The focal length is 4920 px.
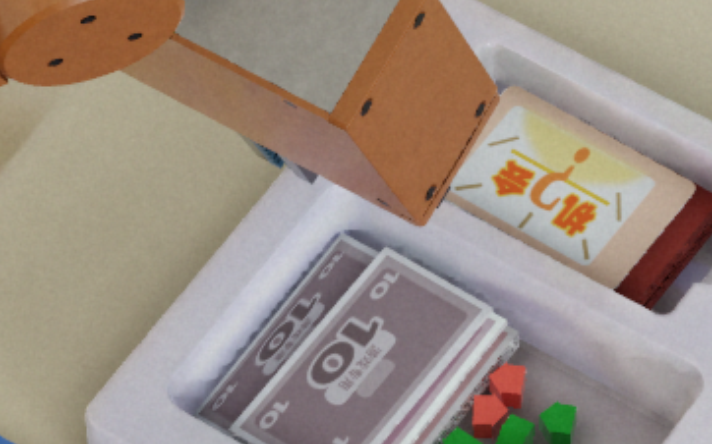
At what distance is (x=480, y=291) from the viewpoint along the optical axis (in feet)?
4.89

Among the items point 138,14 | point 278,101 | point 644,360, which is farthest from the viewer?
point 644,360

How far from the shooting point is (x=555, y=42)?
152.3 cm

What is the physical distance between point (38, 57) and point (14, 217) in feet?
1.28

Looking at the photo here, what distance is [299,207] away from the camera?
1.49 m

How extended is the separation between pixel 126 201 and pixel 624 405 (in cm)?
17.3

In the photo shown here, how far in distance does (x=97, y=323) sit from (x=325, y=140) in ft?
0.75

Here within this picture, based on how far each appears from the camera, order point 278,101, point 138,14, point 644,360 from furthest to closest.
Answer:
1. point 644,360
2. point 278,101
3. point 138,14

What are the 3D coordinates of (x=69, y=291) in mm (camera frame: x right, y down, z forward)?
(-88, 21, 1514)

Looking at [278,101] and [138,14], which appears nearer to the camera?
[138,14]

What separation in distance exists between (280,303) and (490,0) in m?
0.14

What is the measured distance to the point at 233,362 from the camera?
148.4 cm

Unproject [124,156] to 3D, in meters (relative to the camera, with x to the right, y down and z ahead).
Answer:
(-0.072, -0.021, 1.542)

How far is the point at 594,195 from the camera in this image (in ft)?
4.93

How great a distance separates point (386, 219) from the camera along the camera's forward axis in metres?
1.50

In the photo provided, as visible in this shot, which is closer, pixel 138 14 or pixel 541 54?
pixel 138 14

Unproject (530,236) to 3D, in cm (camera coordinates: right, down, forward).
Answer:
(5.3, 0.4, 149.6)

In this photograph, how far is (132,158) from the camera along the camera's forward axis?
5.058 ft

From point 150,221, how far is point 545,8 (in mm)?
147

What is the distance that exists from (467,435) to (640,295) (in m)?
0.07

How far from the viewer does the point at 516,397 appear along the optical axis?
1.47 m

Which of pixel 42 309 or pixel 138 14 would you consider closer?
pixel 138 14

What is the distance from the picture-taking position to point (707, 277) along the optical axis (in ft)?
4.87
